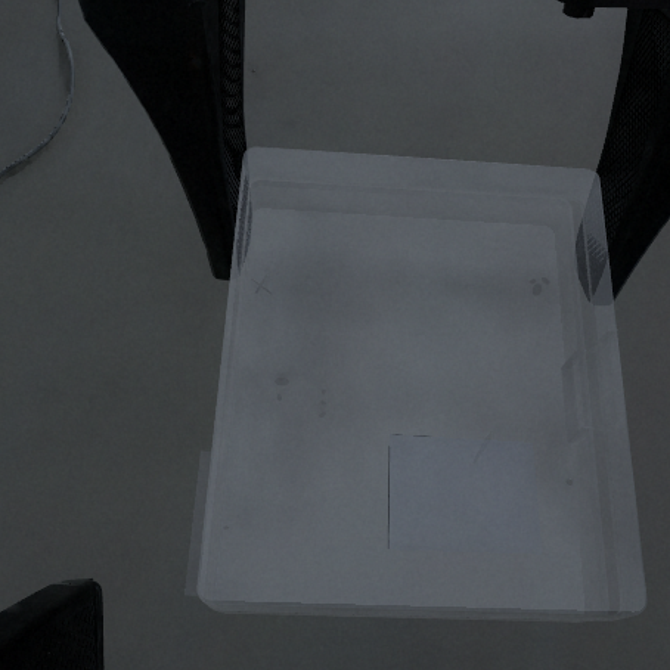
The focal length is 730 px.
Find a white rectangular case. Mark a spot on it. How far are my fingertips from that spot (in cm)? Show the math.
Where the fingertips would meet: pixel (399, 646), depth ≈ 11.7 cm
White rectangular case: pixel (341, 402), depth ≈ 15.5 cm
Forward = object depth - fingertip depth = 15.5 - 11.7 = 3.8 cm
Right of the fingertips ≈ -1.1 cm
Down from the fingertips ≈ -3.8 cm
Total distance = √(forward² + right² + down²) = √(3.8² + (-1.1)² + (-3.8)²) = 5.5 cm
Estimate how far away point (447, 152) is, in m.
0.315
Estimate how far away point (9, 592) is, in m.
0.237
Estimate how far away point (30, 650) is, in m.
0.096
